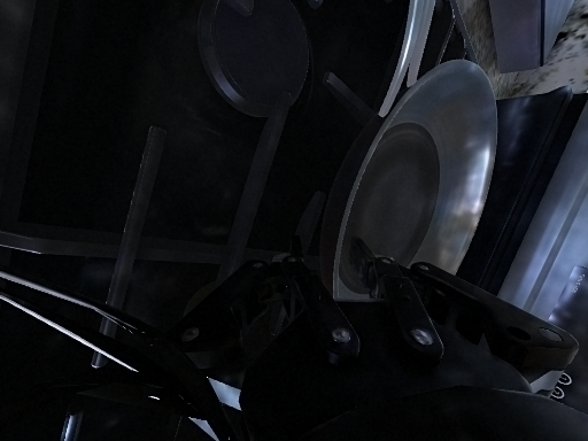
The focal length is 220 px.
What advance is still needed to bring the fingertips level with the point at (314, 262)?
Around 2.2 cm
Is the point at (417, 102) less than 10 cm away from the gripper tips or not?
Nope
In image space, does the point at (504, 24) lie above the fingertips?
Yep
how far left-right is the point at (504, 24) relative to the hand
26.9 cm right
